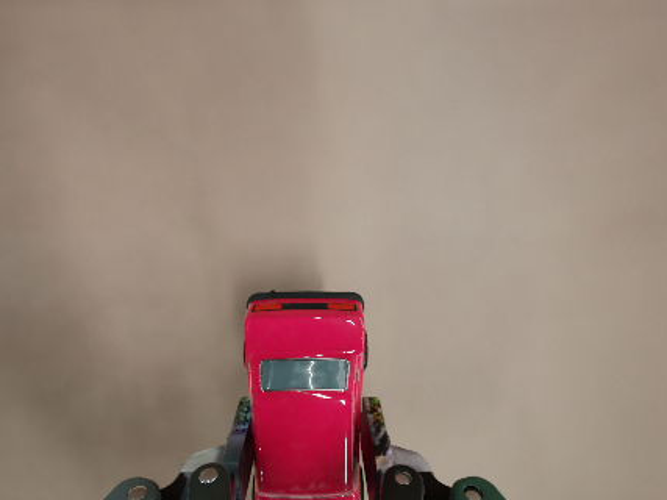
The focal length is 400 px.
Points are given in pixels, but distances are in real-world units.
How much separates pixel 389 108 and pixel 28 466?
303 mm

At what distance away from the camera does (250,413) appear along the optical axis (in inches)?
5.85

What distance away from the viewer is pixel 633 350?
0.233m

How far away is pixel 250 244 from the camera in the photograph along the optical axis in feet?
0.694

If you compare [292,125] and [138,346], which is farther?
[138,346]

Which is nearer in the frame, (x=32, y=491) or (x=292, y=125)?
(x=292, y=125)

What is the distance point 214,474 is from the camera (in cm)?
11.7

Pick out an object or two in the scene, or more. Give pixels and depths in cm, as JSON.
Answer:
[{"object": "red toy car", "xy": [313, 367], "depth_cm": 13.8}]

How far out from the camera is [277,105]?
0.636 ft

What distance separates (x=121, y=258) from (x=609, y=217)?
0.852ft

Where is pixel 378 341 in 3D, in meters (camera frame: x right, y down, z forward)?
(0.025, 0.052, 0.228)

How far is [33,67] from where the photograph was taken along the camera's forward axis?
18.7cm

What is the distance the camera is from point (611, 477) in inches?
10.07

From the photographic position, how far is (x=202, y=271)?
21.5 cm

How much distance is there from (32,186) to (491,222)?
0.782 feet

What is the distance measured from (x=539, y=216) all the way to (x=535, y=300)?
47mm

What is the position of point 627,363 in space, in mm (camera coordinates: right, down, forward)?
(169, 65, 235)

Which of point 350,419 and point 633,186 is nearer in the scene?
point 350,419
